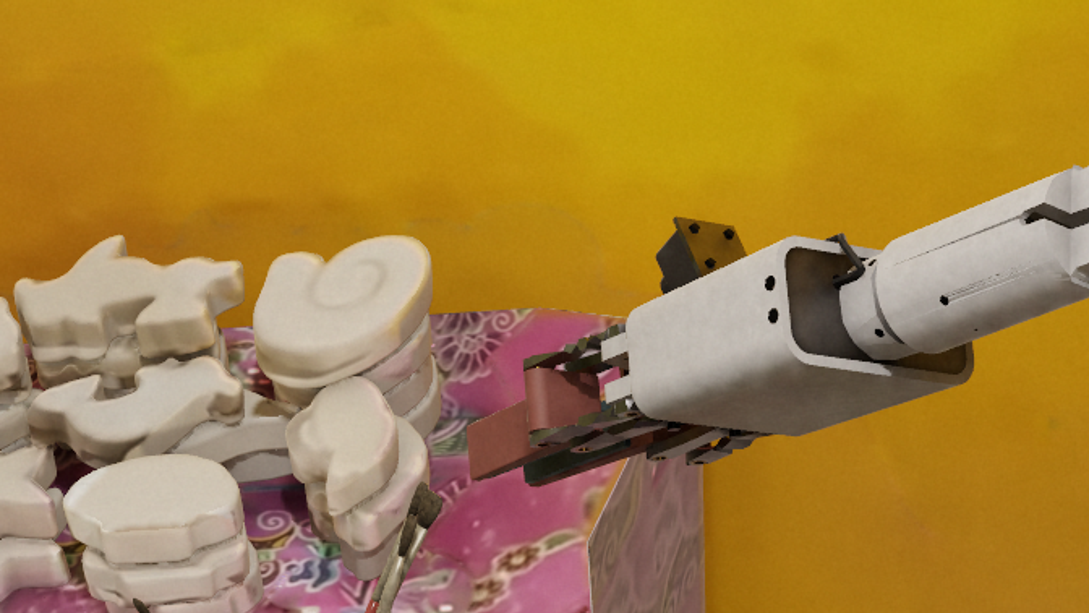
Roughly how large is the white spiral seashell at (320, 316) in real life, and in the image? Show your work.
Real size ≈ 8.0 cm
Endpoints: (253, 329), (432, 296)
Size in the image = √((432 - 253)² + (329 - 296)²) = 182 px
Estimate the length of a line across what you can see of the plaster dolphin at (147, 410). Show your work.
Real size ≈ 9.3 cm
Endpoints: (31, 436), (242, 389)
Size in the image = √((242 - 31)² + (436 - 389)²) = 216 px
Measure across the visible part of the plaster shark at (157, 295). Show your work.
Real size ≈ 9.9 cm
Endpoints: (14, 302), (244, 291)
Size in the image = √((244 - 14)² + (302 - 291)²) = 230 px
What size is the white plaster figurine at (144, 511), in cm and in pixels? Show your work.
Real size ≈ 7.3 cm
Endpoints: (69, 527), (239, 493)
Size in the image = √((239 - 69)² + (527 - 493)²) = 173 px
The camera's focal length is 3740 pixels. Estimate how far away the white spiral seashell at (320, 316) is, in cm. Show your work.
Depth = focal length × real size / size in the image = 3740 × 8.0 / 182 = 164.4 cm
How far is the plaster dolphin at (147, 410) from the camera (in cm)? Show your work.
Depth = focal length × real size / size in the image = 3740 × 9.3 / 216 = 161.0 cm
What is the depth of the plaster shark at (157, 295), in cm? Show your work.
Depth = focal length × real size / size in the image = 3740 × 9.9 / 230 = 161.0 cm
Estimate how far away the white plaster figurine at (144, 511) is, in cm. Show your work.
Depth = focal length × real size / size in the image = 3740 × 7.3 / 173 = 157.8 cm
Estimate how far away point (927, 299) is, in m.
1.195
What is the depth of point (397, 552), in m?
1.414
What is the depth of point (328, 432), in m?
1.570
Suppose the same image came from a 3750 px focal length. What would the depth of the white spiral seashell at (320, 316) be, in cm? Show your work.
Depth = focal length × real size / size in the image = 3750 × 8.0 / 182 = 164.8 cm
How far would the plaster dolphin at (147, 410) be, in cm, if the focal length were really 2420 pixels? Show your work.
Depth = focal length × real size / size in the image = 2420 × 9.3 / 216 = 104.2 cm
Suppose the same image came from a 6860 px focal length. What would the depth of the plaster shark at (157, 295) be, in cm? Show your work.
Depth = focal length × real size / size in the image = 6860 × 9.9 / 230 = 295.3 cm
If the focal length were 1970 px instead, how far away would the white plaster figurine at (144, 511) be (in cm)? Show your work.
Depth = focal length × real size / size in the image = 1970 × 7.3 / 173 = 83.1 cm
